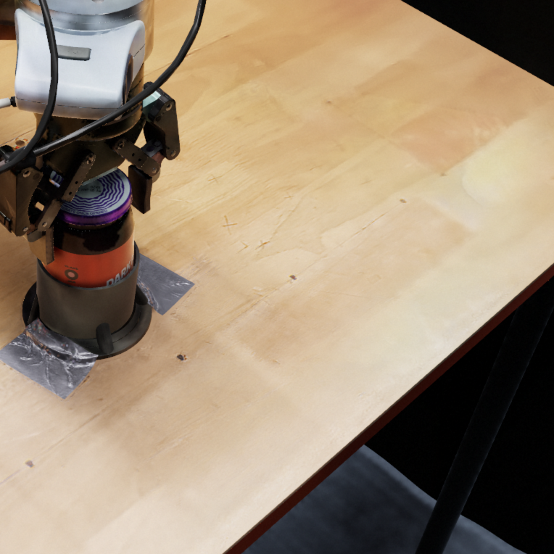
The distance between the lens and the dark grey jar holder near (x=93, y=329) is 0.857 meters.
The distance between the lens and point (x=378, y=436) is 1.858 meters.
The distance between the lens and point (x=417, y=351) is 0.912 meters.
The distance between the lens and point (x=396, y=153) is 1.101 meters.
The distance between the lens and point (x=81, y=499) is 0.771 meters.
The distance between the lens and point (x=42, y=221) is 0.767 meters.
